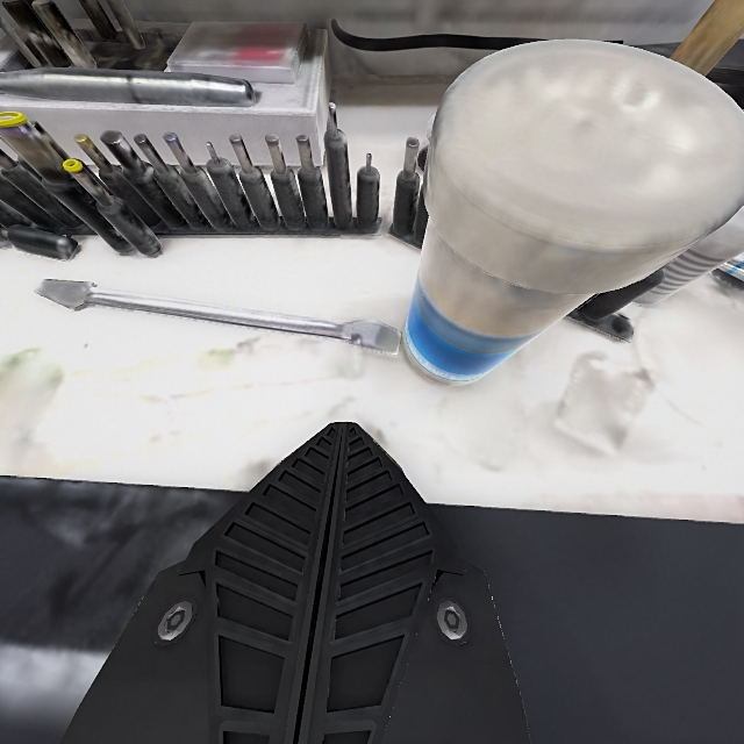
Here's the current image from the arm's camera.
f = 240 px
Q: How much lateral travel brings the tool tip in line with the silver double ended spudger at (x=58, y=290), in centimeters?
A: 14.3 to the left
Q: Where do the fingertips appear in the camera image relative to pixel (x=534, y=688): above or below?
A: Above.
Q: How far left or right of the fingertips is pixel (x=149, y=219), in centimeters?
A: 10.9 to the left
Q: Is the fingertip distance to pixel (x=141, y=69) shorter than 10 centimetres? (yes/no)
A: No.
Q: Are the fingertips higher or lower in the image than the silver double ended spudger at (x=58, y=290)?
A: Lower.
